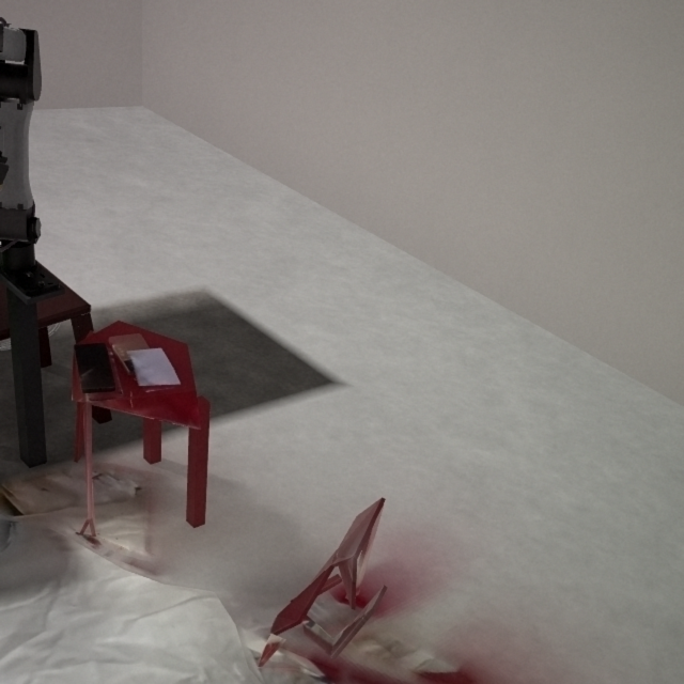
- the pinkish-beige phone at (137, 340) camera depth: 2.1 m
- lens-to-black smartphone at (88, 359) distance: 2.0 m
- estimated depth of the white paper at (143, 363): 2.0 m
